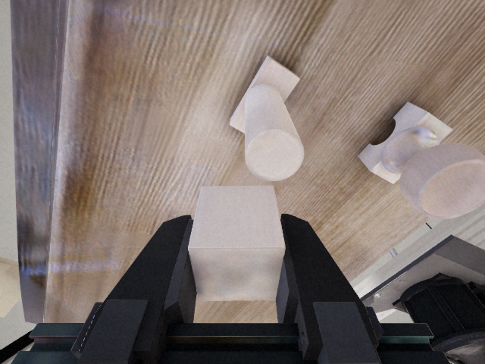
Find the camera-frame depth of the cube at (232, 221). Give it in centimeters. 8.0 cm
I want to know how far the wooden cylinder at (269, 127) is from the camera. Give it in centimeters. 11.5 cm
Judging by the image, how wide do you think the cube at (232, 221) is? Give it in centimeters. 2.9 cm
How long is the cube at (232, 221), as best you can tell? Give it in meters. 0.041 m
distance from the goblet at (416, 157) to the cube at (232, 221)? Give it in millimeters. 149 mm
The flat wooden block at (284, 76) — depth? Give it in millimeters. 185 mm
